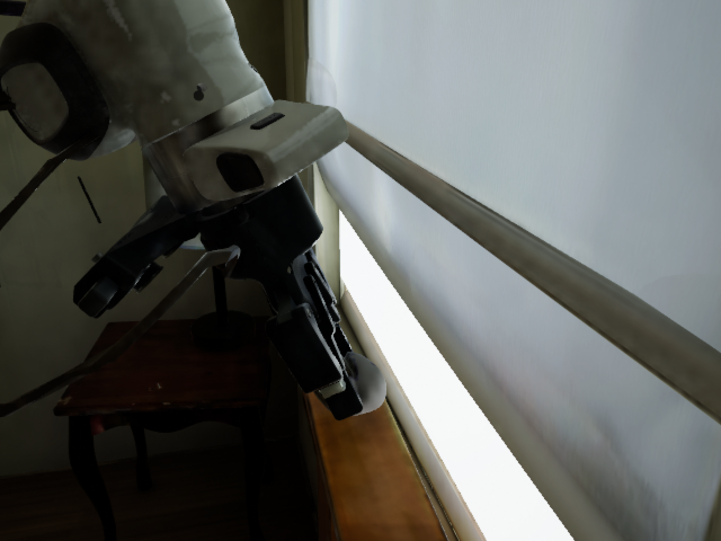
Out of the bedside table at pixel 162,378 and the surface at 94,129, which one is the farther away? bedside table at pixel 162,378
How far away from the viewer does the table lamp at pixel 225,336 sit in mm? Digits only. 1305
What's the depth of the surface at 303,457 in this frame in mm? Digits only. 1711
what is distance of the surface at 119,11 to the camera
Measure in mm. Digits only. 297
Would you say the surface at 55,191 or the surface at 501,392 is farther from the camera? surface at 55,191
